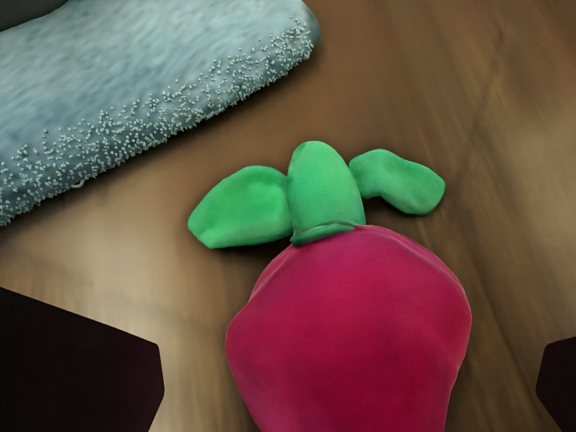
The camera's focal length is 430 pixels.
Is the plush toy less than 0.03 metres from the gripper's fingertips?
Yep
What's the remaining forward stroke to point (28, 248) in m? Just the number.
0.059
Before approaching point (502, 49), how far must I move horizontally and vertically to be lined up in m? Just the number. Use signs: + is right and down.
0.076, -0.063
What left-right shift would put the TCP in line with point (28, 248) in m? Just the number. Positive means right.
-0.098
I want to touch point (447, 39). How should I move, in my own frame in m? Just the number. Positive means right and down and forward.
0.053, -0.067, 0.134
